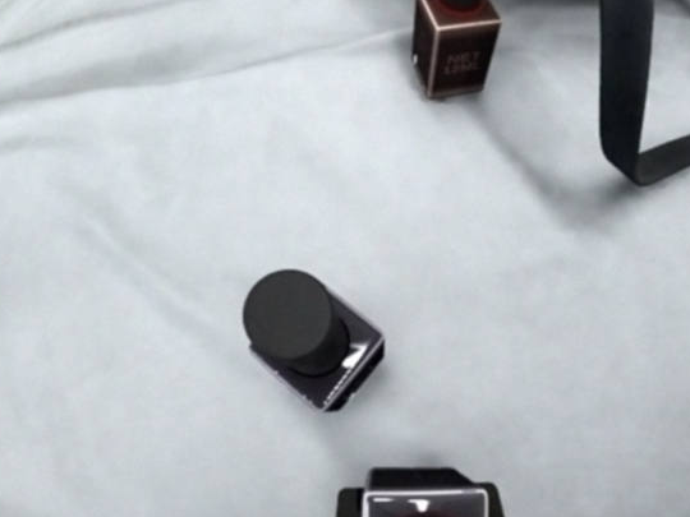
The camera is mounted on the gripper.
> Quick one: fingertip distance to the nail polish bottle at 446,69? Round it.
About 0.15 meters
